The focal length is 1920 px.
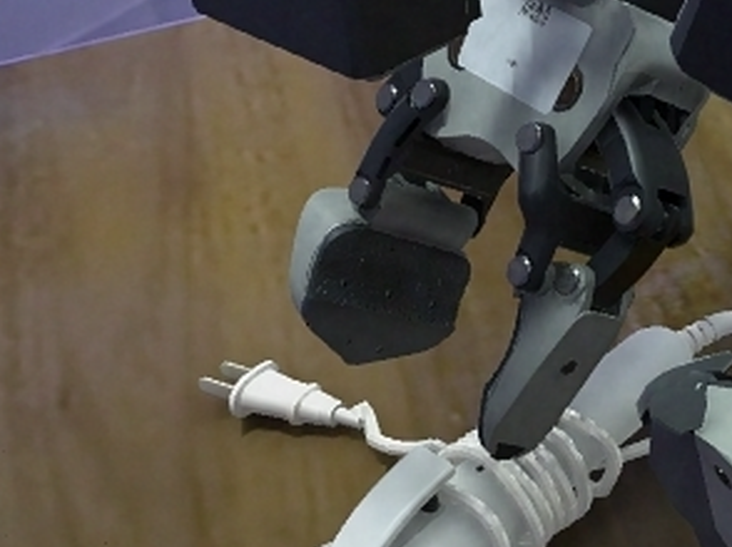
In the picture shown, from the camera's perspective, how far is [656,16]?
48.4 cm

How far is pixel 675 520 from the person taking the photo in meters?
0.576

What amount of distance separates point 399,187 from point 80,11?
0.406 m

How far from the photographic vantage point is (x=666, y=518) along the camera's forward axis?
1.896ft

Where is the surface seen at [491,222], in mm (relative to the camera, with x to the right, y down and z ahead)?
(47, -19, 719)

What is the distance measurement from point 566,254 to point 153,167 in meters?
0.194

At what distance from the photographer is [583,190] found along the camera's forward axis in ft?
1.622

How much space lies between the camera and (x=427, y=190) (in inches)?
21.44

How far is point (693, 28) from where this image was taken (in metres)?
0.246

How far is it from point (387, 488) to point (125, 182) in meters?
0.292

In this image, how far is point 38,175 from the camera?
31.82 inches

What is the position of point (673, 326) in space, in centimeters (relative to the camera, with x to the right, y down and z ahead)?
(10.4, 1.8, 65.0)

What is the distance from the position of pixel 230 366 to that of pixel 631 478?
5.88 inches

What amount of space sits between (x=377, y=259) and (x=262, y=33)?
4.69 inches

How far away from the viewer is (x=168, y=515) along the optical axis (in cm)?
62.1

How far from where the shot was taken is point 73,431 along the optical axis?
2.184 feet

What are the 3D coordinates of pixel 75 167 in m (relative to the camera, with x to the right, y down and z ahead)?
(-0.122, -0.044, 0.807)

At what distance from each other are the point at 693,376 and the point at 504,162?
20.5 centimetres
